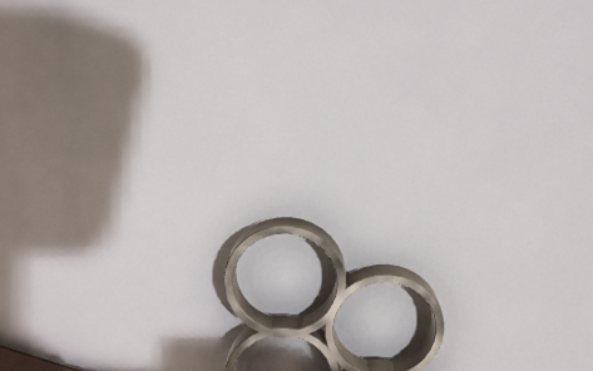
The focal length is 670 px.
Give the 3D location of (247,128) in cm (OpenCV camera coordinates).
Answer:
(-0.9, -1.1, 12.6)

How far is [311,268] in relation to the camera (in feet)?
0.444

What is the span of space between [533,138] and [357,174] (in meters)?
0.033

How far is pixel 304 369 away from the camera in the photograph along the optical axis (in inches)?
5.64

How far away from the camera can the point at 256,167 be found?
129 millimetres

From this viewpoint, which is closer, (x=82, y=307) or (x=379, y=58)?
(x=379, y=58)

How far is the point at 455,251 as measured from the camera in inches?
5.19

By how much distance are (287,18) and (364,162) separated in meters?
0.030

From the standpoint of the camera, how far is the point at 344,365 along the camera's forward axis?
13.5 cm

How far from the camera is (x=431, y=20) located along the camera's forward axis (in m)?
0.117

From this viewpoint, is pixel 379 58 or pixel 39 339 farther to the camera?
pixel 39 339

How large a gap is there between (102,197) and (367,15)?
0.203 feet

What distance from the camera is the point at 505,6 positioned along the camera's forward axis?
0.380 feet

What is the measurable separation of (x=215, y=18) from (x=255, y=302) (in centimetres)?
5.7

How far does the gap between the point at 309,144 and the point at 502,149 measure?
3.6 cm

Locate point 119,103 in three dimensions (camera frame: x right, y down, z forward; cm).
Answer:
(-3.3, -1.5, 12.6)

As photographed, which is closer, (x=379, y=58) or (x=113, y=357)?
(x=379, y=58)

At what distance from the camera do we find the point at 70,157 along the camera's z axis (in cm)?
13.1

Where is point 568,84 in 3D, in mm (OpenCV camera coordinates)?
(49, -18, 119)

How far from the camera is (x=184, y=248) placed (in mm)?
136

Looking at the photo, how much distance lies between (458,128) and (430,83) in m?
0.010
